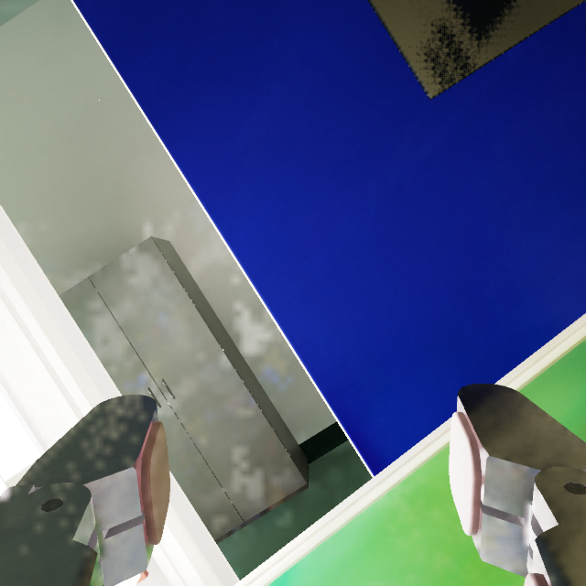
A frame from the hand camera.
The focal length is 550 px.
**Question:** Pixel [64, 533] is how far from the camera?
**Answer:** 0.117 m

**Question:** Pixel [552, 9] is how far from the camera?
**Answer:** 0.632 m

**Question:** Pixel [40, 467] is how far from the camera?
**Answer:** 0.145 m

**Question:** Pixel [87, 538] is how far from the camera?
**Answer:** 0.125 m

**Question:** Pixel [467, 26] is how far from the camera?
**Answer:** 0.635 m

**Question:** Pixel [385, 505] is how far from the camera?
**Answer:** 0.517 m

